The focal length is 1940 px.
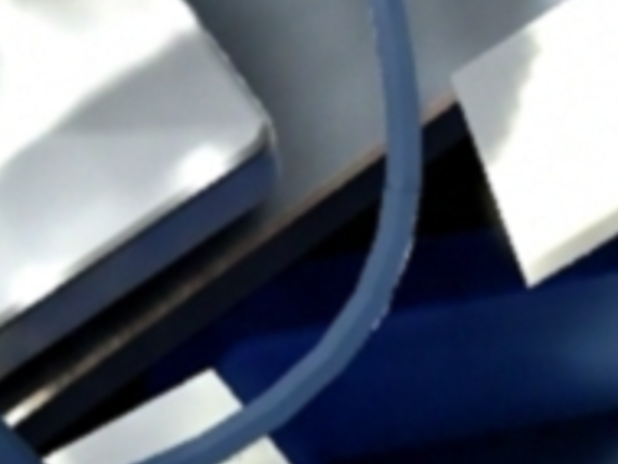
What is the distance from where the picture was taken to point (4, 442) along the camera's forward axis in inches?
6.81

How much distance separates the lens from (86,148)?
0.181 m

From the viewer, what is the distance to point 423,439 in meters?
0.473

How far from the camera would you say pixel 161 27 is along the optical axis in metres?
0.183

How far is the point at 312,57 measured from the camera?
0.201 meters

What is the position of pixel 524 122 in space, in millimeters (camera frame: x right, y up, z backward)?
(22, 11, -198)

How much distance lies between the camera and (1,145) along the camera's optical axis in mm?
181

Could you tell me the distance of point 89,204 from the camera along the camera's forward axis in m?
0.180

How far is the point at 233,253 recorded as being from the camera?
0.647ft

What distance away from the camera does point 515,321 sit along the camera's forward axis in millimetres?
410
